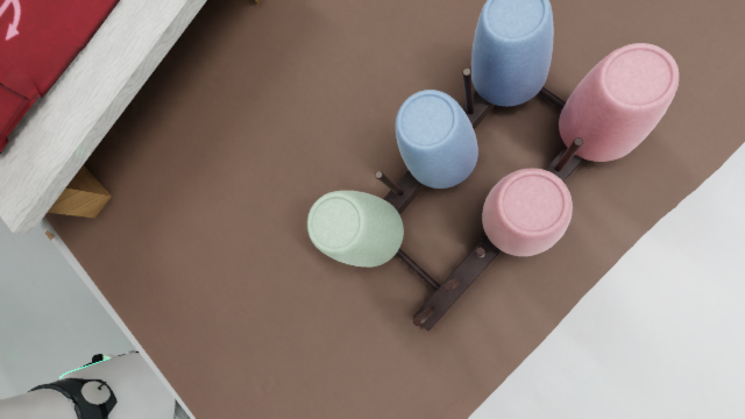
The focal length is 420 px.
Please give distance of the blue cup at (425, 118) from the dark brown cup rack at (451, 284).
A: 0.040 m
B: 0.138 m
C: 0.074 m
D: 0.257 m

B

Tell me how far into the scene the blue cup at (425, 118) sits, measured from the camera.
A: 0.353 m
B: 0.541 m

A

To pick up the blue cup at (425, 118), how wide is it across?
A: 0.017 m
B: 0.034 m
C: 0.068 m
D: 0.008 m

C

